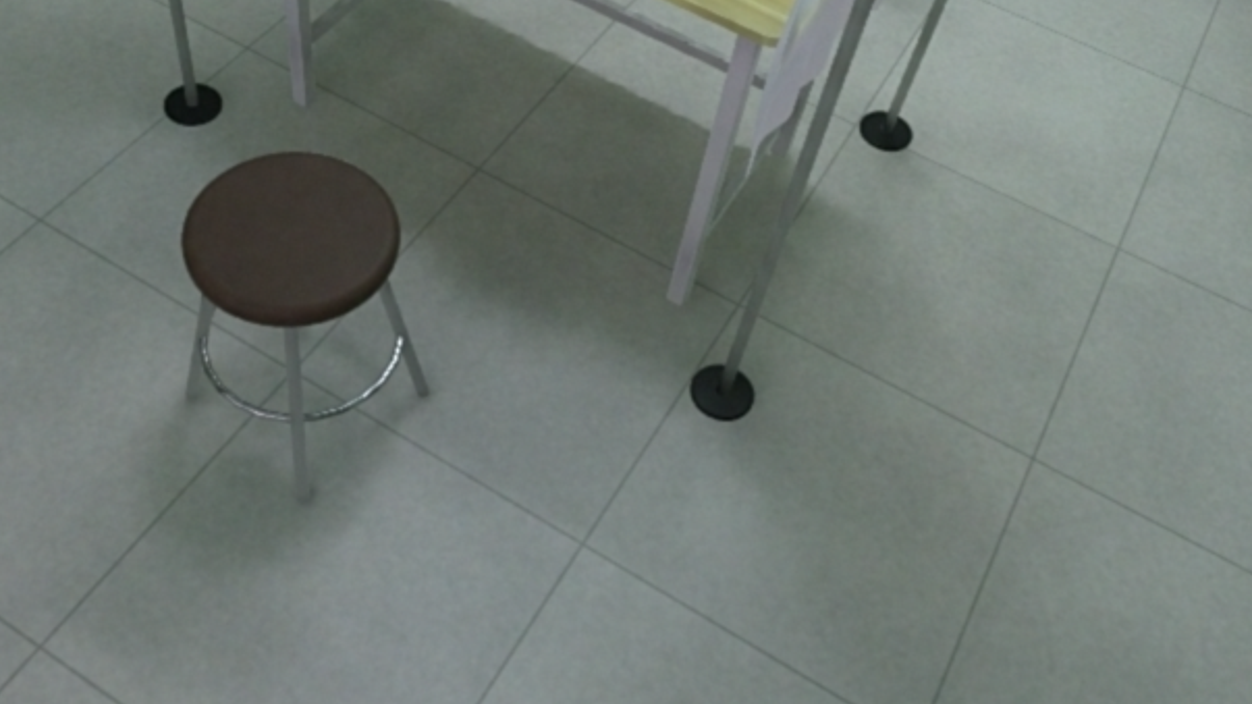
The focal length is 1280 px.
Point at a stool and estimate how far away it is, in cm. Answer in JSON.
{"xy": [241, 246], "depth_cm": 185.1}
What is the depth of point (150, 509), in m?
2.075
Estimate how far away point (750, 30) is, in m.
1.846
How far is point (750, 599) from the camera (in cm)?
208.4
